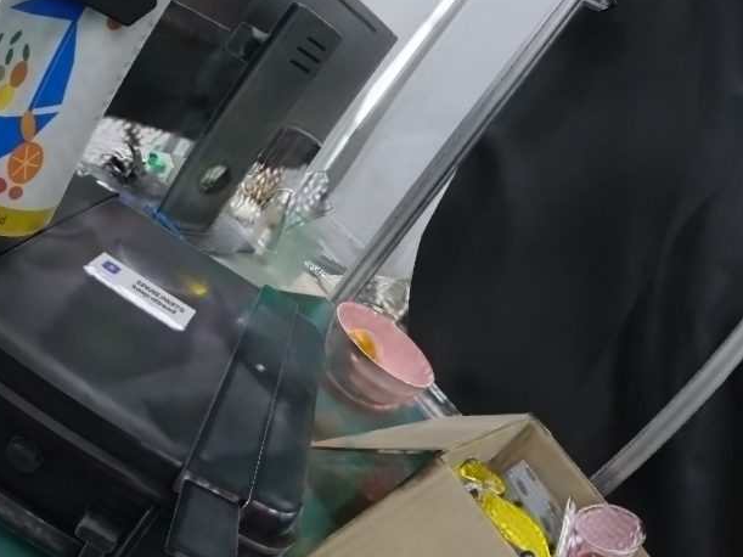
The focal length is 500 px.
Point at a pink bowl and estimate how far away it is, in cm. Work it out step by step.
Position in the image: (367, 387)
Edges: (331, 319), (410, 398)
Size in pixels = sqrt((410 - 331)^2 + (398 - 319)^2) = 112 px
Actual size ≈ 13.0 cm
Distance = focal length * actual size / size in pixels = 500 * 13.0 / 112 = 58.0 cm
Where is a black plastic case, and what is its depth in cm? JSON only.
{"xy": [99, 322], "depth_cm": 23.9}
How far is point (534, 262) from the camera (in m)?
0.725
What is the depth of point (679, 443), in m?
0.515
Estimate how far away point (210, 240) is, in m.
0.701
